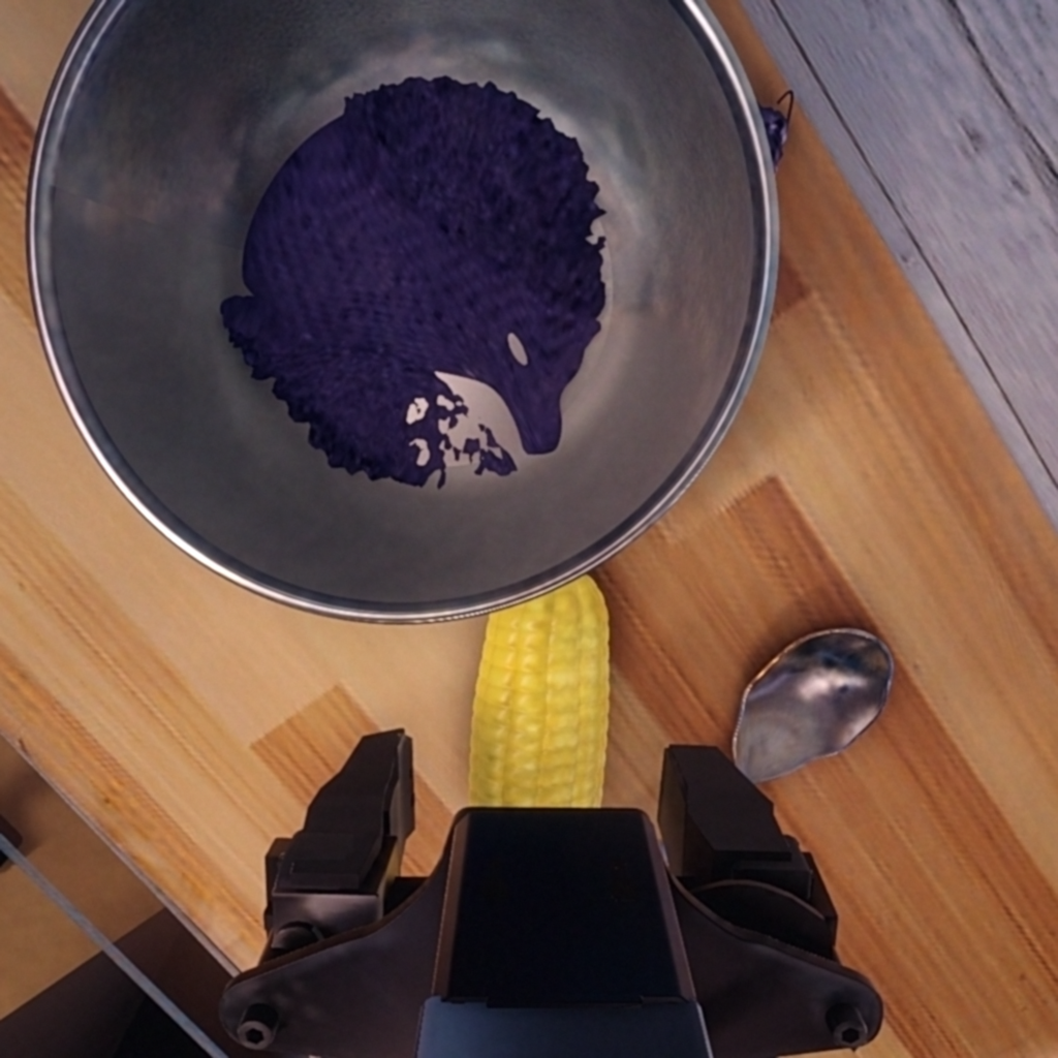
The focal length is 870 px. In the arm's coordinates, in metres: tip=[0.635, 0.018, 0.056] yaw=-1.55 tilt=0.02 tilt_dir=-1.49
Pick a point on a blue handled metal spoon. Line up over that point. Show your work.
Blue handled metal spoon: at (791, 694)
Where the gripper would land: (539, 727)
Offset right in the image ~ 0.063 m
Offset up in the image ~ 0.009 m
Image right, in the arm's axes = (cos(yaw), sin(yaw)) = (cos(-1.55), sin(-1.55)) = (0.021, -1.000)
Image up, in the arm's axes = (-sin(yaw), cos(yaw)) = (1.000, 0.021)
Move = offset right * image right + offset up * image up = 0.063 * (0.021, -1.000) + 0.009 * (1.000, 0.021) = (0.010, -0.063) m
Goal = tip + move = (0.635, 0.018) + (0.010, -0.063) = (0.645, -0.045) m
Length of the move = sqrt(0.010**2 + (-0.063)**2) = 0.064 m
Lined up already (within 0.02 m)? 0.064 >= 0.02, so no
